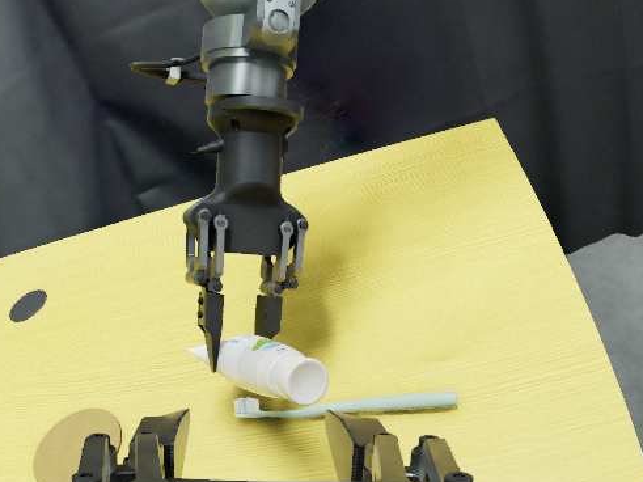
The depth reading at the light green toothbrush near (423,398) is 46.2 centimetres.
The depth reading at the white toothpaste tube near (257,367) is 38.0 centimetres.
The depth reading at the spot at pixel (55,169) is 99.9 centimetres.
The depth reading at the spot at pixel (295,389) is 34.7 centimetres.
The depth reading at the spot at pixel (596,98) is 132.0 centimetres.
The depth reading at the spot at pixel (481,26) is 121.5 centimetres.
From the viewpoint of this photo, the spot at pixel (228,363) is 42.8 centimetres away.
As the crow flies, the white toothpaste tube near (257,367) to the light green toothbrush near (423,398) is 15.1 centimetres.
